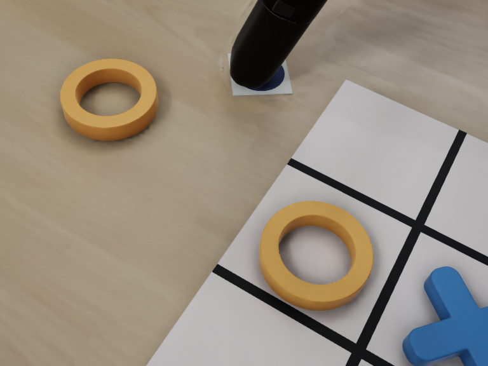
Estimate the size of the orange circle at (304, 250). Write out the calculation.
True span: about 4.1 cm
Opposite edges: (263, 230), (366, 281)
Apparent span = sqrt((366 - 263)^2 + (281 - 230)^2) = 115 px
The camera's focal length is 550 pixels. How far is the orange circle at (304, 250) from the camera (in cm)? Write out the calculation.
Depth = focal length * true span / apparent span = 550 * 4.1 / 115 = 19.6 cm
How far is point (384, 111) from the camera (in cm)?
25.5
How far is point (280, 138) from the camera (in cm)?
24.6
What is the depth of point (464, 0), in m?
0.311
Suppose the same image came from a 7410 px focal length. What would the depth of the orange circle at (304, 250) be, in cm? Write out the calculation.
Depth = focal length * true span / apparent span = 7410 * 4.1 / 115 = 264.2 cm
